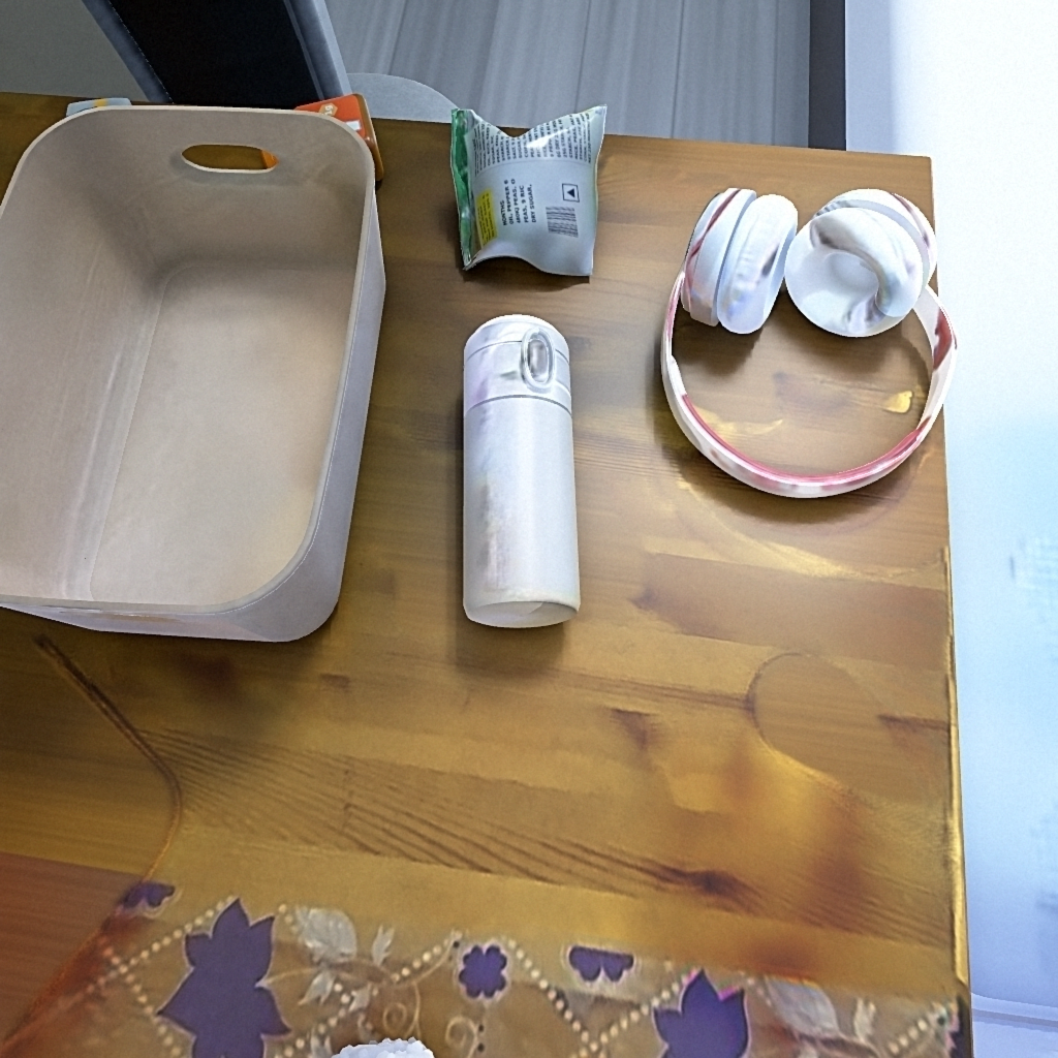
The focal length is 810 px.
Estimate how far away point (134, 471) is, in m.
0.53
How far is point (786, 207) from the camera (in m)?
0.49
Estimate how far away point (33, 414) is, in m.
0.47
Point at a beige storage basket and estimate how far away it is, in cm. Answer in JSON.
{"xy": [231, 347], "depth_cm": 55.5}
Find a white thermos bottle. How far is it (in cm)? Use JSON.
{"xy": [518, 557], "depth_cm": 43.2}
